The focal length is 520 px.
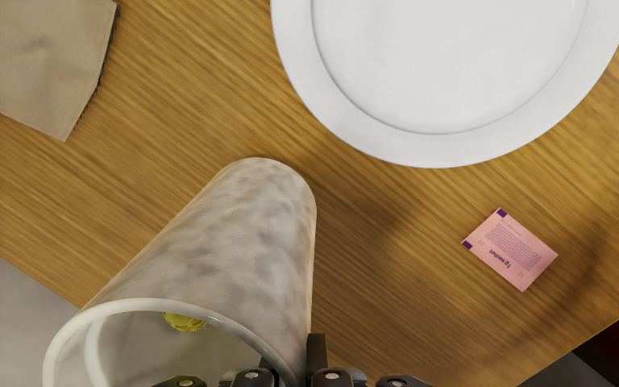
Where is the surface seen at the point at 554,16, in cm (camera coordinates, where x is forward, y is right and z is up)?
(26.4, 12.5, 9.0)

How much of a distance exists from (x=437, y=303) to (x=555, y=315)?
81mm

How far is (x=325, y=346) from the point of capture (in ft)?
0.59

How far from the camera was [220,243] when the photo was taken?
18.9 centimetres

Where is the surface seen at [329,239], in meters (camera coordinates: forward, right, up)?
(0.351, 0.013, -0.031)

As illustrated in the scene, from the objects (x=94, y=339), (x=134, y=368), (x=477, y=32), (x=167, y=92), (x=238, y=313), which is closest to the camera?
(x=238, y=313)

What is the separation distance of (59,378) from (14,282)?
0.930ft

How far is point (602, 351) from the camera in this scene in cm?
132.9

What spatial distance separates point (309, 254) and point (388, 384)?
9.7 cm

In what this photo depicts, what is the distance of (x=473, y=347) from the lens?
0.38m

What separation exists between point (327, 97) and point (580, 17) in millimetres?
138

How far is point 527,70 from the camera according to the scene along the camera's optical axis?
0.908 feet

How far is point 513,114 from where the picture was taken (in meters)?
0.29

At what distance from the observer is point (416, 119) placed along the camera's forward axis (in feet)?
0.97

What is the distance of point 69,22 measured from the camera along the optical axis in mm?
302

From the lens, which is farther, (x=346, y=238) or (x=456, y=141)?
(x=346, y=238)
